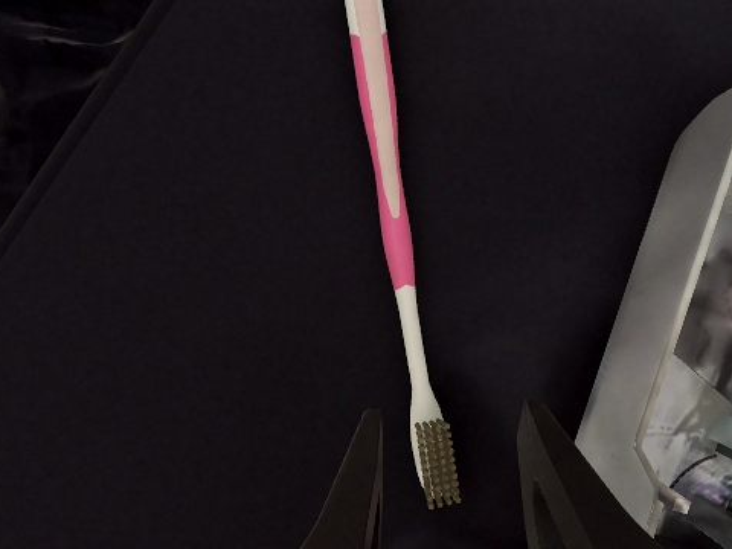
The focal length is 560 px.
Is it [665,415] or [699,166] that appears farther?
[665,415]

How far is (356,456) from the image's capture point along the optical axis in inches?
3.88

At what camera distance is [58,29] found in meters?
0.40

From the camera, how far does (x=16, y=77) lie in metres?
0.38

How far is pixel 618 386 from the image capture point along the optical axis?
0.16 metres

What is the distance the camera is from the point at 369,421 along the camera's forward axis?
10.9 cm

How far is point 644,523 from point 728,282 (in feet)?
0.33

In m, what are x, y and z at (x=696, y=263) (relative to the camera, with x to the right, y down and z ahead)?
(0.088, -0.003, 0.143)

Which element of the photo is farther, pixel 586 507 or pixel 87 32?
pixel 87 32

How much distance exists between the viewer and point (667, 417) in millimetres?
189

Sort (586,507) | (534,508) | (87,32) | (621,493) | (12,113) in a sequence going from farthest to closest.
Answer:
(87,32) > (12,113) > (621,493) > (534,508) > (586,507)

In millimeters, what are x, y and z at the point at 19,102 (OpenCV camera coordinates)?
(-222, -110, 376)

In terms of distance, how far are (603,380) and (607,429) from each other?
1.8 cm

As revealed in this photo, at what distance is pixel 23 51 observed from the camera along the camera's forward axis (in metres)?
0.38

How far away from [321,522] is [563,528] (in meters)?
0.04

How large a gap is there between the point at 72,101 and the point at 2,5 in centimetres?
8.6

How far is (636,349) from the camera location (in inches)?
6.17
